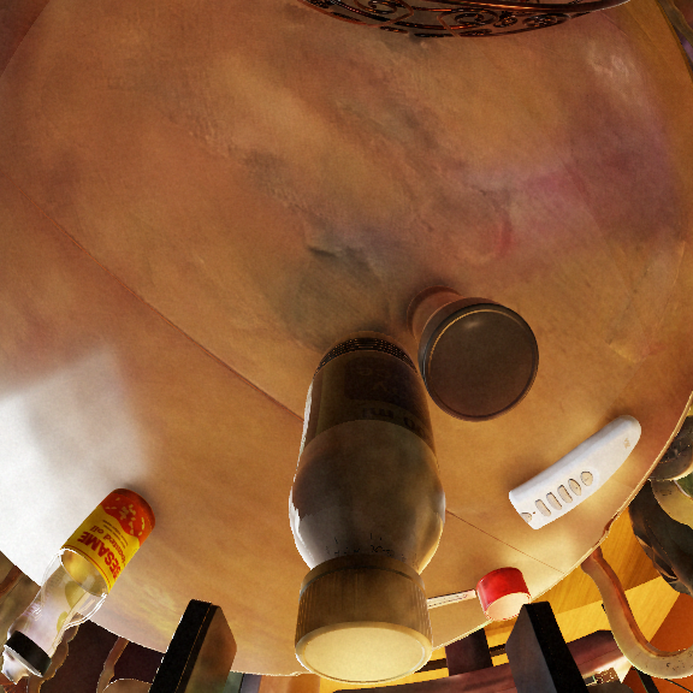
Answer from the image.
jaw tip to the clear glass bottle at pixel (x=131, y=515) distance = 30 centimeters
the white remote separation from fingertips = 26 centimeters
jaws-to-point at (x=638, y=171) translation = 21 centimeters to the right; 17 centimeters up; 19 centimeters forward
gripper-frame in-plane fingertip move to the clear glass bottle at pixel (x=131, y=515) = 22 centimeters to the left; 12 centimeters down
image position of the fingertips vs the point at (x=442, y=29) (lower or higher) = lower
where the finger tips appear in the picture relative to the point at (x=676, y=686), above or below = above
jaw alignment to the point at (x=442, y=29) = 5 centimeters to the right; 26 centimeters up
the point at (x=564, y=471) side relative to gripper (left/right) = right
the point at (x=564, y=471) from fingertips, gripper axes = 16 centimeters to the right; 7 centimeters down; 17 centimeters forward
